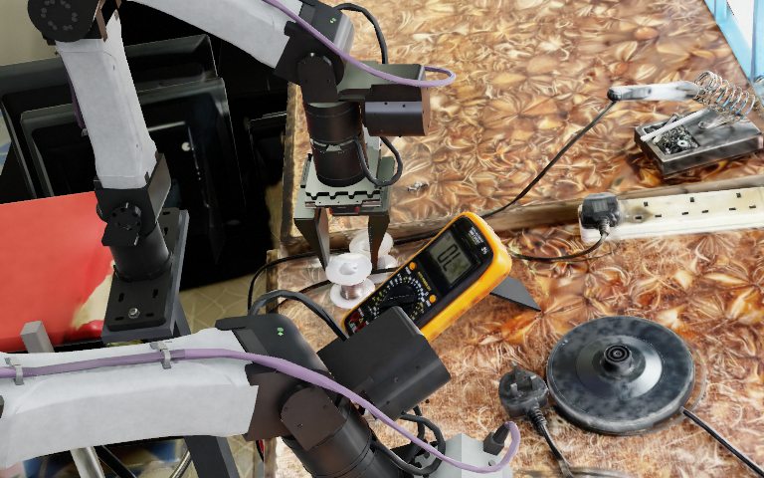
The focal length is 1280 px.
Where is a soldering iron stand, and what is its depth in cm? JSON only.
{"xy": [728, 120], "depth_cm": 151.0}
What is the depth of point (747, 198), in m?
1.423
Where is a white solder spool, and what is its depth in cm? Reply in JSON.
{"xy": [347, 287], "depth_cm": 140.0}
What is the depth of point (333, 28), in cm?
125.7
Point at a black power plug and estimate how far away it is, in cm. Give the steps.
Position in the image: (521, 394)
Opposite edges: (514, 418), (539, 376)
Apparent size = √((539 - 514)² + (418 - 376)²) = 49 px
Real size ≈ 4.8 cm
Distance = focal length · real size / apparent size = 1280 · 4.8 / 49 = 125.4 cm
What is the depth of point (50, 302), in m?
2.002
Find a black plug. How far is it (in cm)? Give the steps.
Position in the image: (607, 209)
Opposite edges: (582, 209), (621, 217)
Apparent size = √((621 - 582)² + (217 - 209)²) = 40 px
Real size ≈ 4.4 cm
Distance = focal length · real size / apparent size = 1280 · 4.4 / 40 = 140.8 cm
